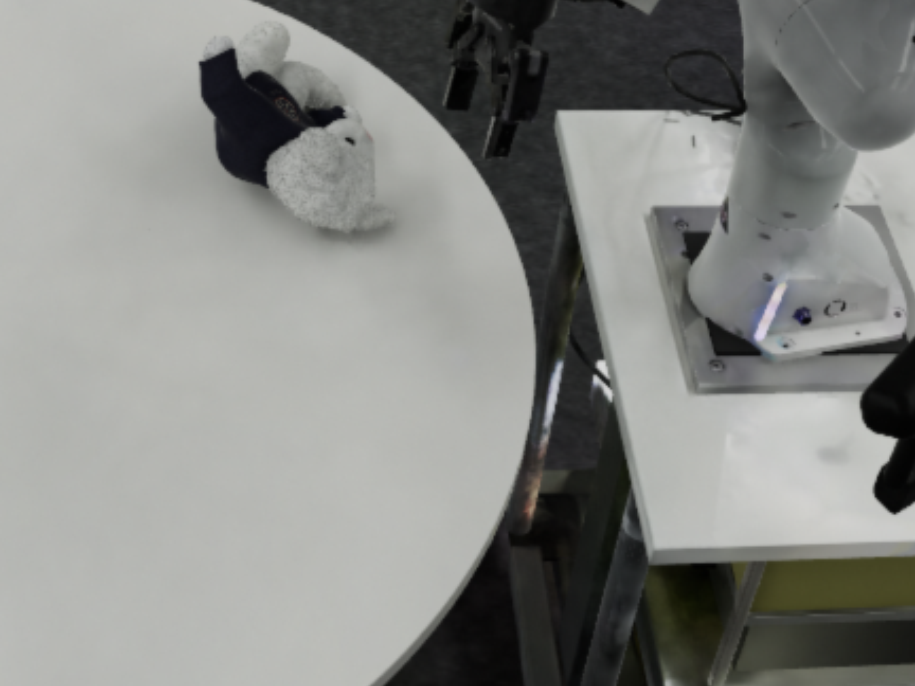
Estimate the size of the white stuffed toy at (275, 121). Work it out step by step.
Real size ≈ 25.6 cm
Edge pixels: (207, 42), (368, 228)
Size in the image = √((368 - 207)² + (228 - 42)²) = 246 px
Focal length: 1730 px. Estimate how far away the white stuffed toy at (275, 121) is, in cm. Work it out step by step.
Depth = focal length · real size / size in the image = 1730 · 25.6 / 246 = 180.0 cm
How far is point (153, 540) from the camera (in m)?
1.530
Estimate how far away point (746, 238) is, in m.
1.667
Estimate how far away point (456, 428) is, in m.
1.662
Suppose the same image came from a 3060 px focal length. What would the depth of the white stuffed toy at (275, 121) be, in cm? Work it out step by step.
Depth = focal length · real size / size in the image = 3060 · 25.6 / 246 = 318.4 cm
